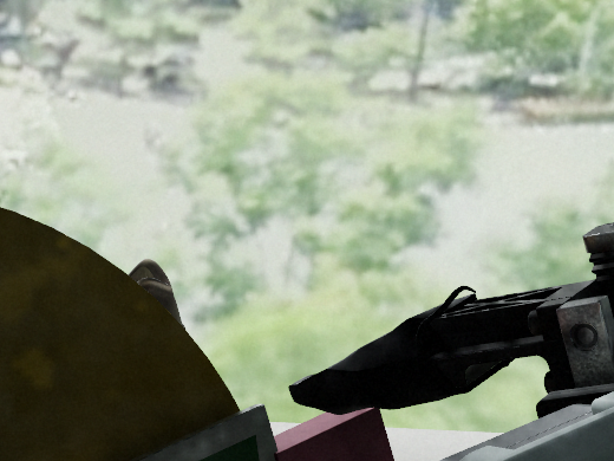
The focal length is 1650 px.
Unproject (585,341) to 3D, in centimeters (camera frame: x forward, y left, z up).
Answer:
(33.4, -5.6, -2.2)

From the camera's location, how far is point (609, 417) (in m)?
0.282

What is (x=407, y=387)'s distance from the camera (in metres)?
0.362

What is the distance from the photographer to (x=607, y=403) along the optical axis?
0.953 ft

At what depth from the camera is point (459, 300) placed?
37.2 centimetres

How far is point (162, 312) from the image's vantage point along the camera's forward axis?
38.3 centimetres

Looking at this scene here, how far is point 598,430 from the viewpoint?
0.281 m

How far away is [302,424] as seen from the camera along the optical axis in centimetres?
41.5

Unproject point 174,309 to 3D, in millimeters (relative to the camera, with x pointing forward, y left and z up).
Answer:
(762, 61, -36)

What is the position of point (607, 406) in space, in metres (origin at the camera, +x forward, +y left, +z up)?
(0.290, -0.053, -0.031)

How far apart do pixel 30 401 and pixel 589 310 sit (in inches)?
4.84

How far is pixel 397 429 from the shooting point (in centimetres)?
91.8

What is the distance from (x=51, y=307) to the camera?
36.6 centimetres
